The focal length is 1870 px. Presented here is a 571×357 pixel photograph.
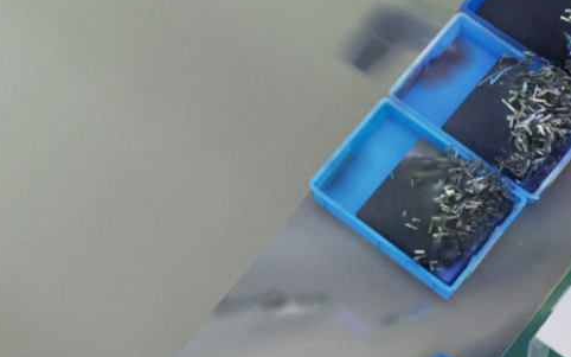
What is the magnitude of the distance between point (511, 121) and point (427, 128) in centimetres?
22.8

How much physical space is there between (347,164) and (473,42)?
437 mm

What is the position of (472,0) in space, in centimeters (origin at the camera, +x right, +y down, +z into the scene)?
(44.8, -42.7, 448.3)

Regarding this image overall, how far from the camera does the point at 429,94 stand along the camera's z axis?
4.481m

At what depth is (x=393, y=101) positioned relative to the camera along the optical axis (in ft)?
14.423

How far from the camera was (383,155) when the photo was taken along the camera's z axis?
4430mm

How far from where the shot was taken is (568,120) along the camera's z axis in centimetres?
432.4

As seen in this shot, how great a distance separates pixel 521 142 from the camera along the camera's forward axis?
4241 mm

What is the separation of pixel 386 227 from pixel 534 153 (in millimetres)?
383

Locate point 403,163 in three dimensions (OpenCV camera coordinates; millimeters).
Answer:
(274, -36, 4351)

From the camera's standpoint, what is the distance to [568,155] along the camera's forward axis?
14.144ft

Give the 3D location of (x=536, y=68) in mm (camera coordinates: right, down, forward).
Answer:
(591, -260, 4404)

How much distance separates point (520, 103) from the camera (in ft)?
13.907

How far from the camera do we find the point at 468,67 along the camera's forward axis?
450.0 centimetres

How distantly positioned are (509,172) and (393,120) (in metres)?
0.324

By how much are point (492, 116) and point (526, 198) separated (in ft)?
0.682

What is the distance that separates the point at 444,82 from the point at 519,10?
0.814ft

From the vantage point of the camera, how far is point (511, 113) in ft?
13.971
